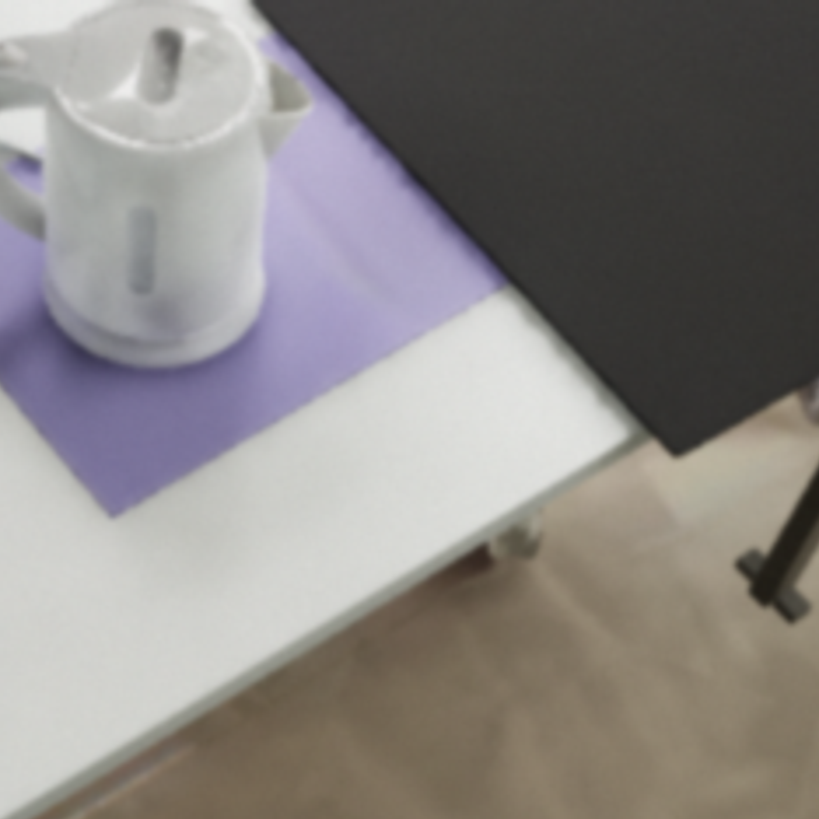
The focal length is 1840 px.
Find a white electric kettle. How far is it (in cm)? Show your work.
Pixel: (145, 99)
Endpoints: (26, 35), (258, 267)
Size in pixels = √((258 − 26)² + (267 − 35)²) = 328 px
Actual size ≈ 19.0 cm
Depth = focal length × actual size / size in pixels = 1840 × 19.0 / 328 = 106.6 cm
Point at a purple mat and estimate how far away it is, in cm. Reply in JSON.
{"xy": [330, 306], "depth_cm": 114.4}
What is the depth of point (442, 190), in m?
1.192
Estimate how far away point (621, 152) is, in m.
1.223
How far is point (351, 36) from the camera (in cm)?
126.4
